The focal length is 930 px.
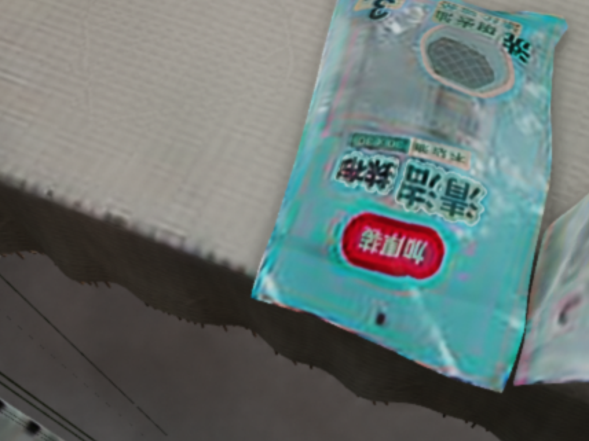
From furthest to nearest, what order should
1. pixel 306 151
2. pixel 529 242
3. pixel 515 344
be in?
pixel 306 151 > pixel 529 242 > pixel 515 344

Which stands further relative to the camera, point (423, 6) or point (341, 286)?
point (423, 6)

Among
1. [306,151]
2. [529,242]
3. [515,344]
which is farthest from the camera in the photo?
[306,151]

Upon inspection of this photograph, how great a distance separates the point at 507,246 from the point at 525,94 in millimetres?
115

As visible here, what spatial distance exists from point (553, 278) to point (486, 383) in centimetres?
8.2

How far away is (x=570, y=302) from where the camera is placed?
530 millimetres

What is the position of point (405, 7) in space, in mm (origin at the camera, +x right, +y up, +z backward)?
(77, 149, -649)

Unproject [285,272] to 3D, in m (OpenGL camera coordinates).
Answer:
(-0.006, -0.032, -0.581)

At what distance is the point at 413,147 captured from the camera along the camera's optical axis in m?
0.601

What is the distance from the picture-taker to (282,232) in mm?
599

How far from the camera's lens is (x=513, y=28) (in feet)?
2.107

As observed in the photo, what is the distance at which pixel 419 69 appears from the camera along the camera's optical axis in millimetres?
621

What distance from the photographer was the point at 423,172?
23.41 inches

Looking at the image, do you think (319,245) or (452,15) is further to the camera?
(452,15)

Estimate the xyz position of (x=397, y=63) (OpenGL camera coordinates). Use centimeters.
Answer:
(6.9, 10.6, -62.6)

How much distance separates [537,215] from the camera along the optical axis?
57.9 cm

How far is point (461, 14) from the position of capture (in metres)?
0.645

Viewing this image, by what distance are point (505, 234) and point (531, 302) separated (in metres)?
0.045

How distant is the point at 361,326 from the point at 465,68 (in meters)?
0.190

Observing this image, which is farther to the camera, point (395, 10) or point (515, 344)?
point (395, 10)

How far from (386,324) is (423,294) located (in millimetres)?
29

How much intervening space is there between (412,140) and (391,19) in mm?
96

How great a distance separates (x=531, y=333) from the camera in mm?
545
